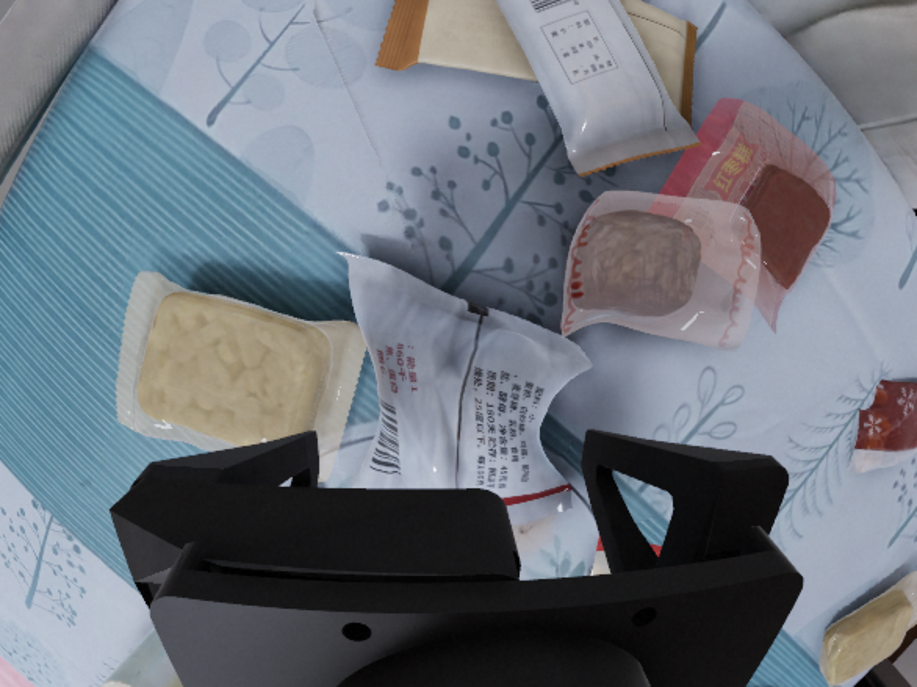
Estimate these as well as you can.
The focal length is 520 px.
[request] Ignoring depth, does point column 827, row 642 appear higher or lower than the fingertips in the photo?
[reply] Lower
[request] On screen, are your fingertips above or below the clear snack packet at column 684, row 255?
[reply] Below
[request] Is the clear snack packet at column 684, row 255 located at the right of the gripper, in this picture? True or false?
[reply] True
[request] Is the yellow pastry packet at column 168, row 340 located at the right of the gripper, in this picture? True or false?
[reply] False
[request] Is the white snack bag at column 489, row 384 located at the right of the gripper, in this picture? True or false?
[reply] True
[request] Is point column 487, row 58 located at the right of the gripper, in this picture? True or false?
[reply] True
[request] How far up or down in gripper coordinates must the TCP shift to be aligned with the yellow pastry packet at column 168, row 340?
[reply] Up by 2.6 cm
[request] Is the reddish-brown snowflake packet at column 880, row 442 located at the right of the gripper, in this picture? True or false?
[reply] True
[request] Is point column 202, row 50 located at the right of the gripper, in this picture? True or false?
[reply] False
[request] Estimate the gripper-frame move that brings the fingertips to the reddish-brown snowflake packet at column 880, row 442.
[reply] Right by 25.0 cm; down by 2.7 cm; forward by 3.2 cm
